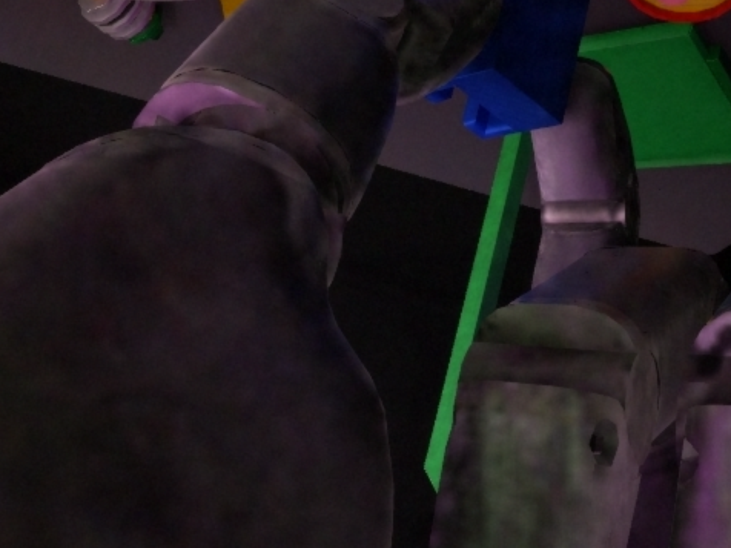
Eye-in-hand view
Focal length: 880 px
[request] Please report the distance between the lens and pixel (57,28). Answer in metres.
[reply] ~0.615 metres
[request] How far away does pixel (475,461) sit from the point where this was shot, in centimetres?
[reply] ~7.0 centimetres
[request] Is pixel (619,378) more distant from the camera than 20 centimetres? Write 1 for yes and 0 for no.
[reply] 0
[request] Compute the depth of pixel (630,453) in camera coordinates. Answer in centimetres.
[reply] ~7.0 centimetres
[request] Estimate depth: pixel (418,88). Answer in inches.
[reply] ~4.5 inches
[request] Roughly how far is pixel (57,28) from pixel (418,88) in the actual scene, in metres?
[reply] ~0.566 metres
